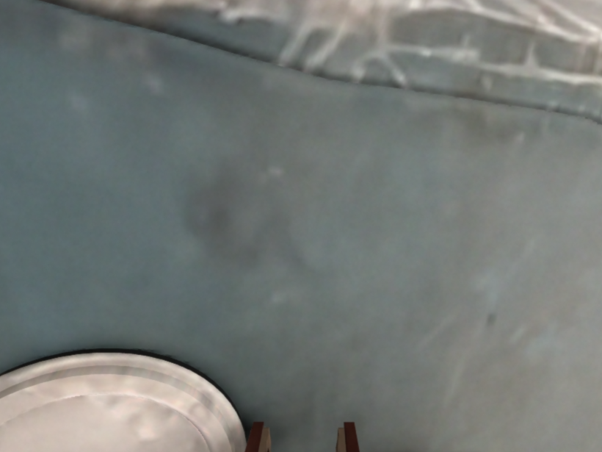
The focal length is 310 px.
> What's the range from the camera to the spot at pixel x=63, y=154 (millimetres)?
84
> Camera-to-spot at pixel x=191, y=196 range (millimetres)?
93
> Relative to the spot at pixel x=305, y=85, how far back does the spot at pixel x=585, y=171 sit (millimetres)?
30
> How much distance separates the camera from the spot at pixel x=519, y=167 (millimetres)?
112
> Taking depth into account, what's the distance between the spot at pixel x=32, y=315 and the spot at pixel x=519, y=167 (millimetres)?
168
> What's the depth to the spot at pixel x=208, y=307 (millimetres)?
104
